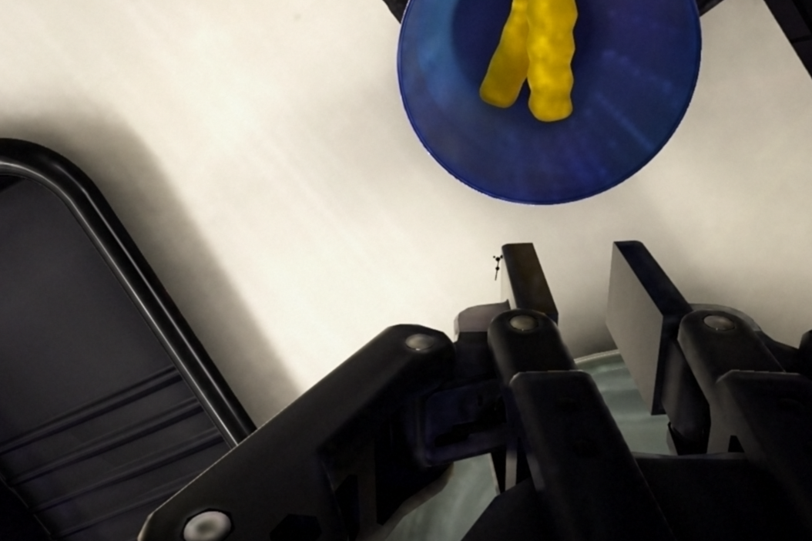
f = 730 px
does pixel (x=303, y=5) fall within 400 millimetres of gripper tips
Format: JSON
=> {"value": true}
